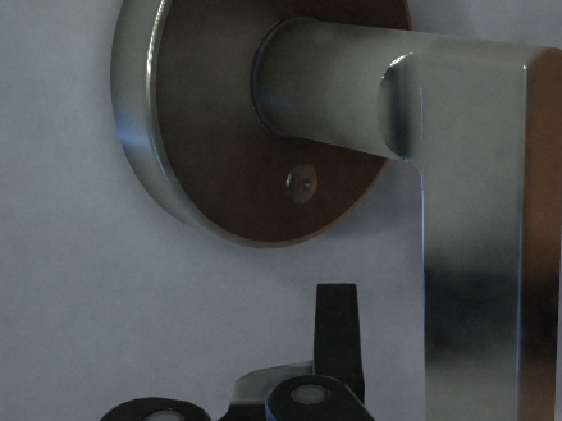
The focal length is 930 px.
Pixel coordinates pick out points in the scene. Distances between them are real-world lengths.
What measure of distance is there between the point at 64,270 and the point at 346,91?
5.7cm

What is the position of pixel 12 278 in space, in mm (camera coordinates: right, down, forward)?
(-44, 11, 155)

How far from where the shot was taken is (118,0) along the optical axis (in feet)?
0.516

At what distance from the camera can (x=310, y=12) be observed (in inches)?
6.71

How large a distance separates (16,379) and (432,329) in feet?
0.232

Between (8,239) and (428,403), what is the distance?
7.6 centimetres

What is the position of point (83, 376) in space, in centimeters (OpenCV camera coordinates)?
(-3.5, 3.0, 16.9)

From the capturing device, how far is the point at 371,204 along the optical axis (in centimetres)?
21.0

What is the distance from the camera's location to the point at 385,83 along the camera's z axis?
14.4 centimetres

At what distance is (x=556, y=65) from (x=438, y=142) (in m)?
0.022

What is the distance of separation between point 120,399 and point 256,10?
0.248 feet

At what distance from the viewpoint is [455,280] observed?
149 millimetres

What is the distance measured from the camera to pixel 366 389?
0.223 meters

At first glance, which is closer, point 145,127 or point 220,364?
point 145,127

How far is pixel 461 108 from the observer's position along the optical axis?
0.138 meters

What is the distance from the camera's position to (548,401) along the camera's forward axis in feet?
0.499

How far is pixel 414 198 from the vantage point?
0.722 feet

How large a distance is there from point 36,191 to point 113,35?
29mm

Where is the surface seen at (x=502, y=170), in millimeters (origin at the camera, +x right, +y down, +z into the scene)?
(33, -6, 136)
